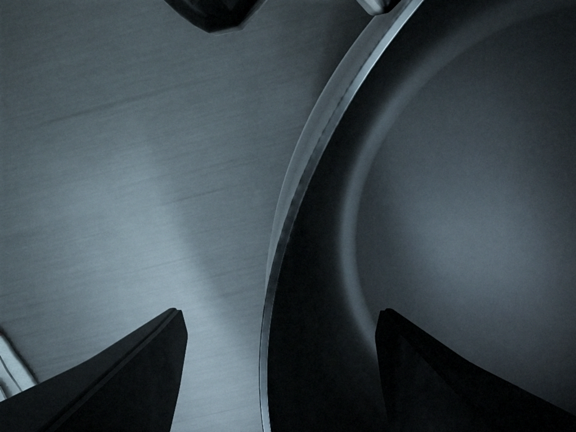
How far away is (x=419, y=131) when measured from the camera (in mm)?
196

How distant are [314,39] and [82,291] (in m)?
0.144

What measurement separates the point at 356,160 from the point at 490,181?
5.5cm

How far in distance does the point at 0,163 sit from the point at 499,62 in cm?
20.0

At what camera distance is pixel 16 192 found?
20.7 cm

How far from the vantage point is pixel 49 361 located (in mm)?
229

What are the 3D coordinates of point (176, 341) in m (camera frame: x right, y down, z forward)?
(-0.024, 0.028, 0.110)

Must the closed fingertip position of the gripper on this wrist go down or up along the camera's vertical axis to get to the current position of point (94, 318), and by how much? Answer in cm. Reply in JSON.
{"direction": "down", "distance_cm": 2.1}

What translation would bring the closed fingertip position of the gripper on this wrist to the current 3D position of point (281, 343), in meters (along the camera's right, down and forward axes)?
(0.000, 0.017, 0.045)

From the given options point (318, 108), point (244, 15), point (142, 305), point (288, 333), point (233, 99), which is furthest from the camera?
point (142, 305)

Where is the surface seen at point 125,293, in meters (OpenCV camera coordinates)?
(-0.071, 0.034, 0.219)

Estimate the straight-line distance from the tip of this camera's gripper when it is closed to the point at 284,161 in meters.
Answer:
0.096

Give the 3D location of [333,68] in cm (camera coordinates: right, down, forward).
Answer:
(1.8, -5.6, 19.2)

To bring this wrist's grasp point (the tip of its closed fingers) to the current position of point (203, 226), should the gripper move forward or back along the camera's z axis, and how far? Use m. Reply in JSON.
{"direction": "forward", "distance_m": 0.092}

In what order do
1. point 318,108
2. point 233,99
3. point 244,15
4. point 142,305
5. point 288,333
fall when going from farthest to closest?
point 142,305 > point 233,99 > point 288,333 > point 318,108 > point 244,15

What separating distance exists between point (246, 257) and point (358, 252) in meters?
0.048

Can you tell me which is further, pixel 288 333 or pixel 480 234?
pixel 480 234

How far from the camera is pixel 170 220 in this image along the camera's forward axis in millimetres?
210

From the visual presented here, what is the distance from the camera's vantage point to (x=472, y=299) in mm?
215

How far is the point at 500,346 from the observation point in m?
0.222

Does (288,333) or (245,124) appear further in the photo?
(245,124)

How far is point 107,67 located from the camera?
0.633 ft

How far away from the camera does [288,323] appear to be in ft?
0.585

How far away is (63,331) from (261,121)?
5.10 inches

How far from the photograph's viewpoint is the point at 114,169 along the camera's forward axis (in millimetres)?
204

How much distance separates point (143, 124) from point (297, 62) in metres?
0.065
